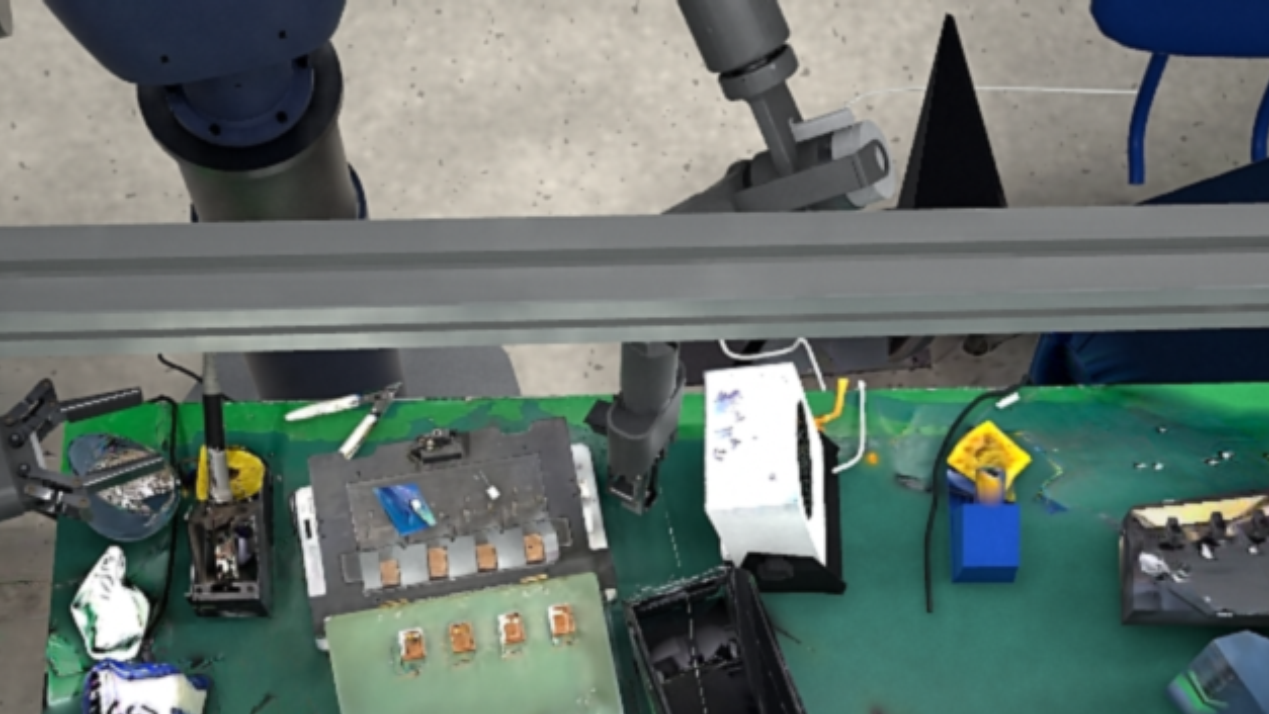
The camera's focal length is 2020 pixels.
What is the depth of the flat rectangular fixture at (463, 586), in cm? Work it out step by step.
Physical span ≈ 28.2 cm
Opposite edges: (312, 615), (613, 558)
Apparent span = √((613 − 312)² + (615 − 558)²) = 306 px
Depth = focal length × physical span / apparent span = 2020 × 28.2 / 306 = 186.2 cm
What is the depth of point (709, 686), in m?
1.974
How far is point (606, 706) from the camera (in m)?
1.828
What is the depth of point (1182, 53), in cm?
237.8
